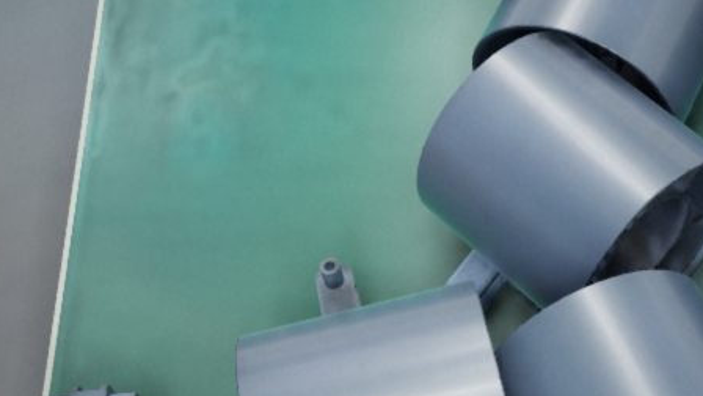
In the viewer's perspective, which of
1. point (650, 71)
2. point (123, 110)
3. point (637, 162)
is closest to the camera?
point (637, 162)

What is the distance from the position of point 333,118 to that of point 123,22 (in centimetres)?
7.6

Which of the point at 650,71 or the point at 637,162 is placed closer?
the point at 637,162

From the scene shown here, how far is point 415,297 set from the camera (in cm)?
31.2

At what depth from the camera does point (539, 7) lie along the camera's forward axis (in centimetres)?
34.1

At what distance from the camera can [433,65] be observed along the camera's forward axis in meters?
0.402

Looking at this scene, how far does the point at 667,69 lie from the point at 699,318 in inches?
2.62

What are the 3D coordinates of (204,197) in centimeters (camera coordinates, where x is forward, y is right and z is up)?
(39.2, -3.9, 0.0)

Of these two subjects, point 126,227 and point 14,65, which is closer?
point 126,227

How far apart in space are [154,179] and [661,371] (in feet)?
0.541

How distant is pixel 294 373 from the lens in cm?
29.9

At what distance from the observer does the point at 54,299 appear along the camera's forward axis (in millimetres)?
1210

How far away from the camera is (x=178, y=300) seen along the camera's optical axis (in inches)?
14.80

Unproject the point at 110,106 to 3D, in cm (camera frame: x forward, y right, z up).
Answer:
(41.4, -6.8, 2.6)

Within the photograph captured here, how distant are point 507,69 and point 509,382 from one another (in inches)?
2.89

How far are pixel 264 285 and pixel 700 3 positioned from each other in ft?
0.421

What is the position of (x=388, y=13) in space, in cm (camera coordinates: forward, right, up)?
(41.5, 1.0, 5.2)

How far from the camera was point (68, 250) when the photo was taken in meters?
0.390

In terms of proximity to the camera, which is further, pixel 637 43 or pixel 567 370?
pixel 637 43

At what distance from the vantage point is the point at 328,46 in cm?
41.2

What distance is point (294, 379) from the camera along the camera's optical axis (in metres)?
0.298

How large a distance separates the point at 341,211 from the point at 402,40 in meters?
0.057

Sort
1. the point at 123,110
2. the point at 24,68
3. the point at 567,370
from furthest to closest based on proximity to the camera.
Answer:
the point at 24,68, the point at 123,110, the point at 567,370
